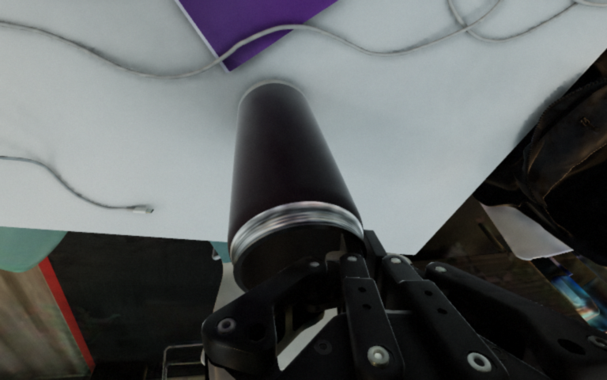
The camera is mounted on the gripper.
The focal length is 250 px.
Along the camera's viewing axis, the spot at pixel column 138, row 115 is 11.1 in out.
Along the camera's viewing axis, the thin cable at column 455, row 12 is 10.3 in out.
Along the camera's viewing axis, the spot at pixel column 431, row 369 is 2.7 in out.
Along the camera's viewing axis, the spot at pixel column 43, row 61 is 9.4 in out.
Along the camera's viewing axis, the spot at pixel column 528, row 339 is 3.3 in out.
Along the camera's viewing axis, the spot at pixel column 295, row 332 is 4.2 in out.
